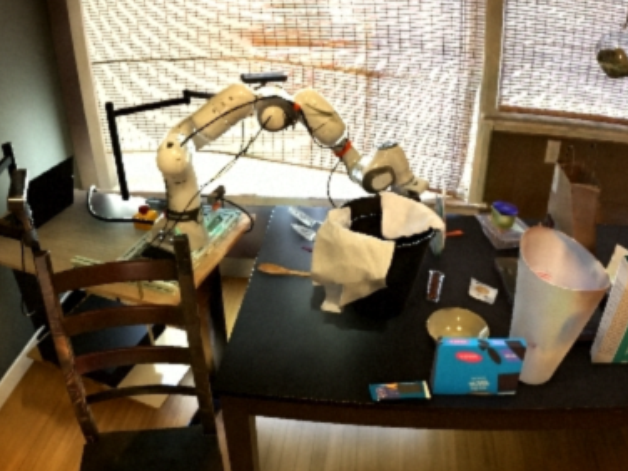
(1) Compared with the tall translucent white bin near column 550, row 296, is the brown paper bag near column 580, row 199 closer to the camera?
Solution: no
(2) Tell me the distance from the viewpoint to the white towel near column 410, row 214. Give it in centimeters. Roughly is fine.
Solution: That's 139 cm.
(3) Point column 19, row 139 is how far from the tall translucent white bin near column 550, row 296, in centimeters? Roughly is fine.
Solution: Around 219 cm, point to point.
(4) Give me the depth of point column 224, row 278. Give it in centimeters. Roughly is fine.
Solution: Around 285 cm.
